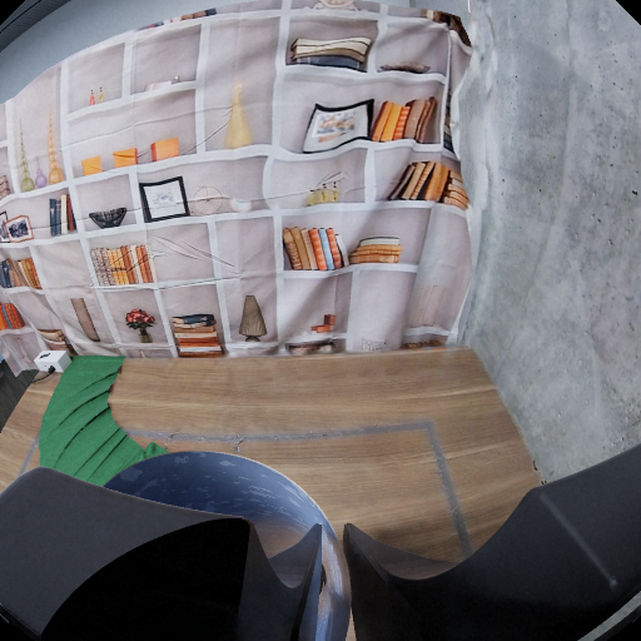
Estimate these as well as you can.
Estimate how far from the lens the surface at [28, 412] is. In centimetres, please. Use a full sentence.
From the lens, the surface at [28, 412] is about 58.1 centimetres away.

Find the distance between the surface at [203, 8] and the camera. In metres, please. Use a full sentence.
The surface at [203, 8] has a depth from the camera of 0.708 metres.

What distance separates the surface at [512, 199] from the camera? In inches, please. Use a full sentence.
The z-distance from the camera to the surface at [512, 199] is 22.2 inches.

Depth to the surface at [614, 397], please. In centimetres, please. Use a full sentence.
The surface at [614, 397] is at a depth of 31.0 centimetres.

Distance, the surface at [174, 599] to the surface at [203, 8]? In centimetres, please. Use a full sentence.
The distance of the surface at [174, 599] from the surface at [203, 8] is about 160.6 centimetres.

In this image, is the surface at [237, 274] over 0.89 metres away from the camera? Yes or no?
No.

